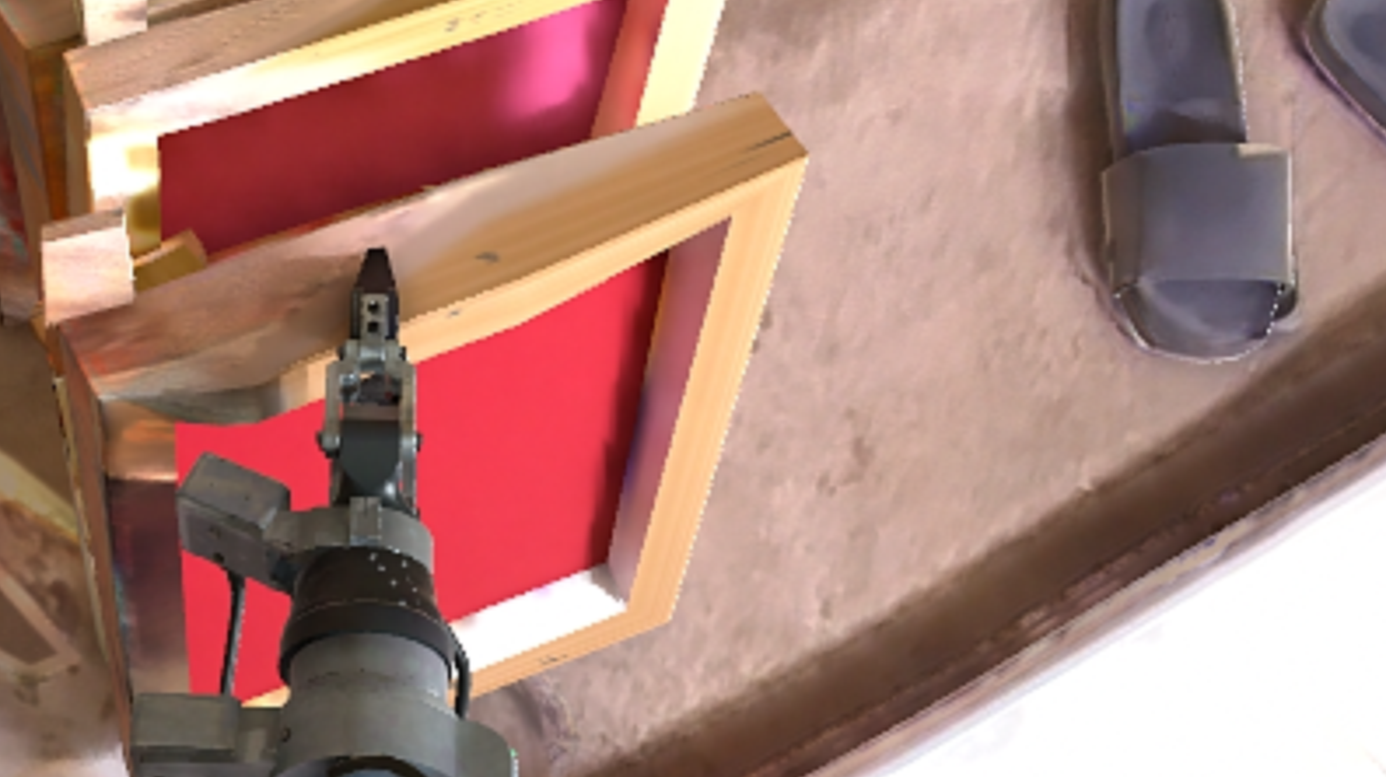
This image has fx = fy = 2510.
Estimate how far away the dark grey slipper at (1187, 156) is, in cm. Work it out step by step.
Actual span ≈ 10.9 cm
Endpoints: (1113, 159), (1291, 154)
Span in pixels = sqrt((1291 - 1113)^2 + (159 - 154)^2) = 178 px
Depth = focal length * actual span / span in pixels = 2510 * 10.9 / 178 = 153.7 cm
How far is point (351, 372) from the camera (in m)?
1.022
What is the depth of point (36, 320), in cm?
115.2
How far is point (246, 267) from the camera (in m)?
1.078
